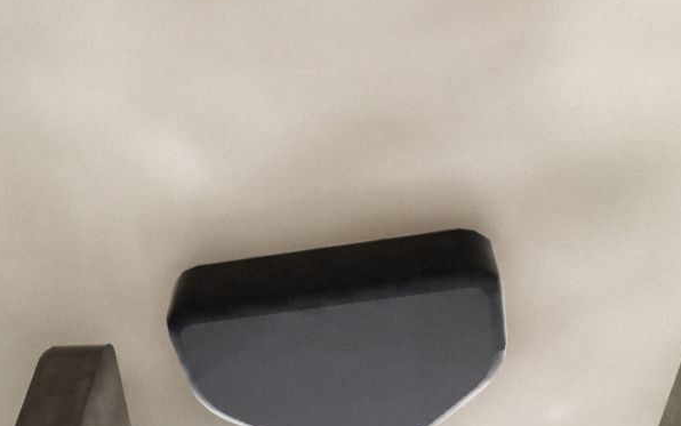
What's the z-distance of the black rounded block @ (343, 335) from the camera? Answer in cm. Roughly is fine. The camera is 10 cm from the black rounded block @ (343, 335).
Please tell me the depth of the surface at (299, 415) as seen from the camera. Answer in cm. Roughly is fine. Roughly 11 cm.
How far does the surface at (367, 283) lie from the point of view of this shot? Answer in cm. Roughly is fine. Roughly 10 cm.
please estimate depth for the surface at (392, 297)
Answer in cm. Roughly is fine. Roughly 10 cm from the viewpoint.
What distance separates the surface at (341, 258) from the camera? Answer in cm. Roughly is fine. Around 10 cm.
Checking: how far is the surface at (336, 396) from my camera right now? Answer in cm. Roughly is fine. The surface at (336, 396) sits about 11 cm away.
